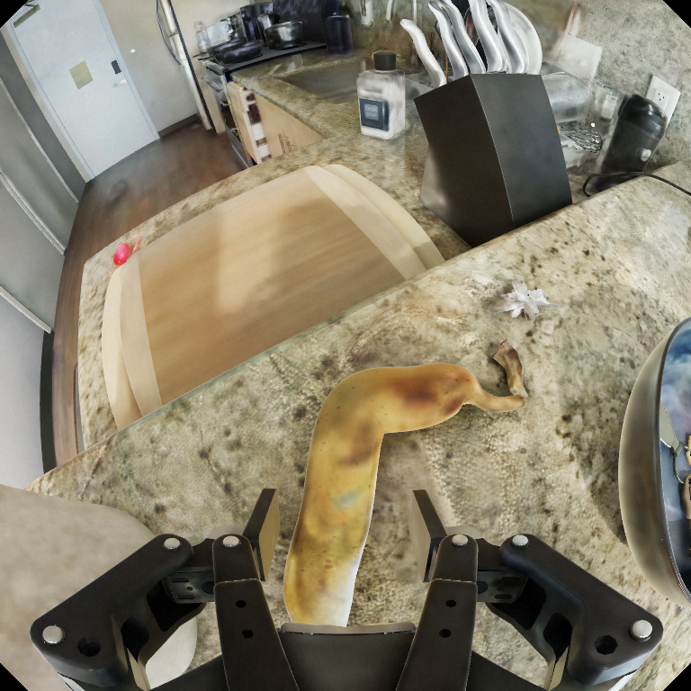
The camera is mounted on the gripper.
the knife block @ (514, 152) z distance from camera - 26.4 cm
d(pixel (373, 435), the knife block @ (514, 152)) - 31.4 cm
distance camera to pixel (202, 640) - 12.4 cm
pixel (456, 187) depth (from camera) - 34.5 cm
pixel (536, 519) ↔ pixel (456, 187) distance - 35.5 cm
depth of pixel (415, 572) - 14.0 cm
